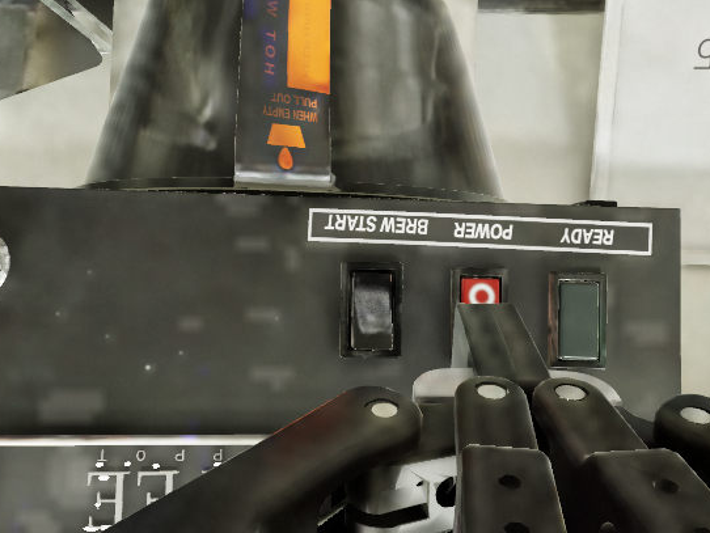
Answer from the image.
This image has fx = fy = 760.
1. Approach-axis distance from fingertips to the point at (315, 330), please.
The point at (315, 330): 24 millimeters.
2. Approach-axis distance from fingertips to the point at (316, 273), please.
The point at (316, 273): 29 millimeters.
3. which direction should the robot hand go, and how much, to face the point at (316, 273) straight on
Shift 38 millimeters left and 6 millimeters up.
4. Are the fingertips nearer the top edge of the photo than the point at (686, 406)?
Yes.
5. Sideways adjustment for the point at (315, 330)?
Approximately 38 millimeters left.
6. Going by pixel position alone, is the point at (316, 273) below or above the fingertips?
The point at (316, 273) appears above the fingertips in the image.
